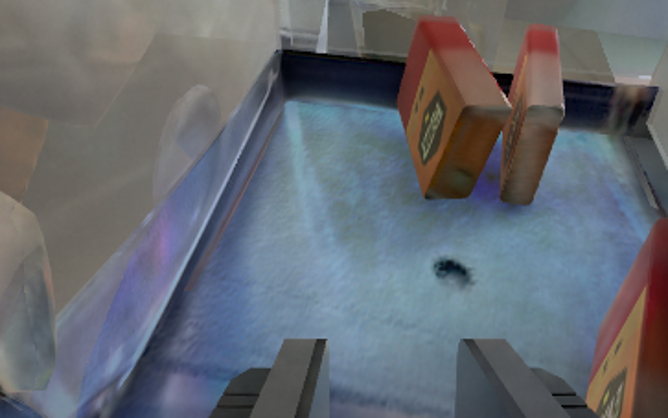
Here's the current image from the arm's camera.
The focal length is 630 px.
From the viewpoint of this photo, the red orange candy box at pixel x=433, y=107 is 0.21 m away.
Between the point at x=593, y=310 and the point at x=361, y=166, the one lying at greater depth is the point at x=361, y=166.
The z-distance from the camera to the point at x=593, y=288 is 0.17 m.
